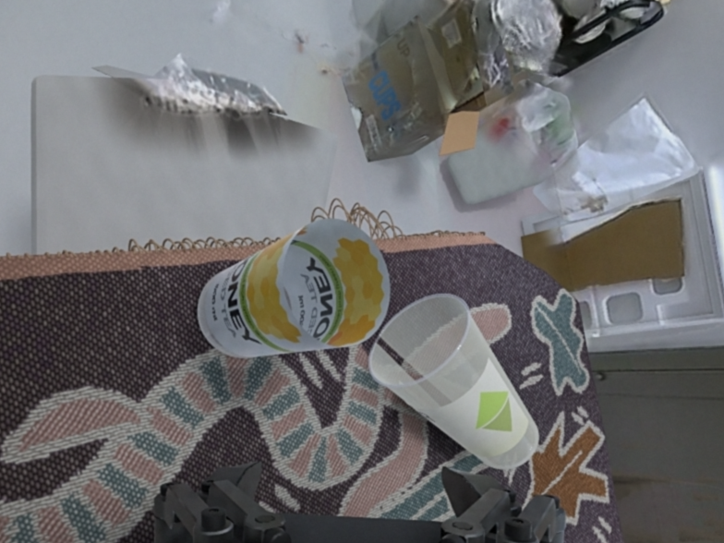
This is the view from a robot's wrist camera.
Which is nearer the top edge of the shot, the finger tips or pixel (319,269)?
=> Pixel (319,269) is closer to the top edge than the finger tips.
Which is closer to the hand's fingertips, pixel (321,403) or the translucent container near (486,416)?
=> The answer is pixel (321,403).
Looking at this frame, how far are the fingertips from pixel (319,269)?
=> Looks like 111 mm.
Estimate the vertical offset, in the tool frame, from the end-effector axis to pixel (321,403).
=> Move 14 mm up.
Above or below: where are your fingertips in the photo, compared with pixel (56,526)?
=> In the photo, the fingertips are above pixel (56,526).
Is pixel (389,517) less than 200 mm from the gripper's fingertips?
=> Yes
